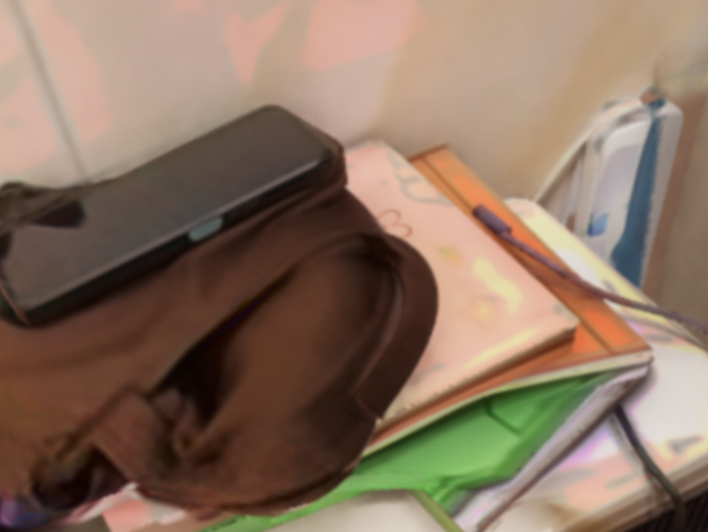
Prompt: Camera-to-black flat box at x=171, y=205 range in centimetres? A rough figure will do. Answer in a sentence.
Response: The black flat box at x=171, y=205 lies at roughly 39cm from the camera.

Prompt: Roughly how long would you say the black flat box at x=171, y=205 is in centimetres? A rough figure will do. Answer in a sentence.
Response: The longest visible dimension of the black flat box at x=171, y=205 is 17cm.

